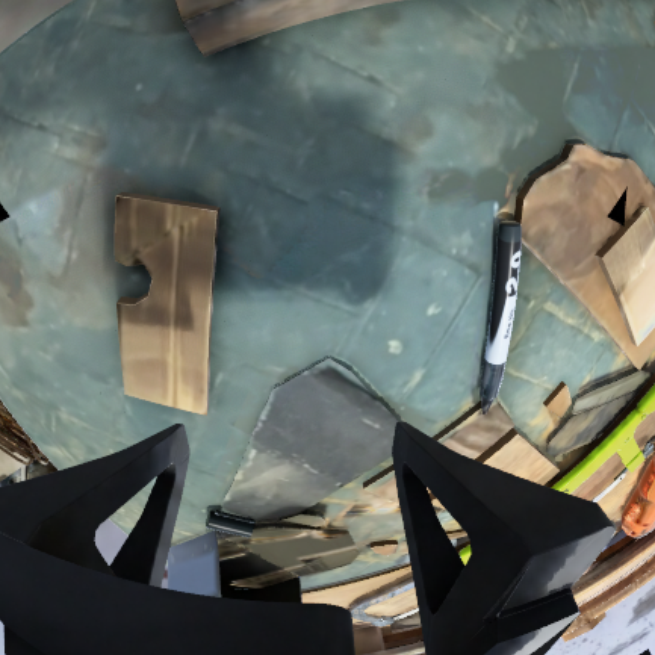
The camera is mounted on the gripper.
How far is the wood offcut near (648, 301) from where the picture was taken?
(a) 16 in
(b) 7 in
b
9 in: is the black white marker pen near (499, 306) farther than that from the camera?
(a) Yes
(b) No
b
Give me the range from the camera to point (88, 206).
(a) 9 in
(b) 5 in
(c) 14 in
b
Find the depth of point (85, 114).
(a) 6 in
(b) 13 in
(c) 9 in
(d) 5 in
d
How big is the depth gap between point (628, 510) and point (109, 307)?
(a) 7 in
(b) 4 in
a
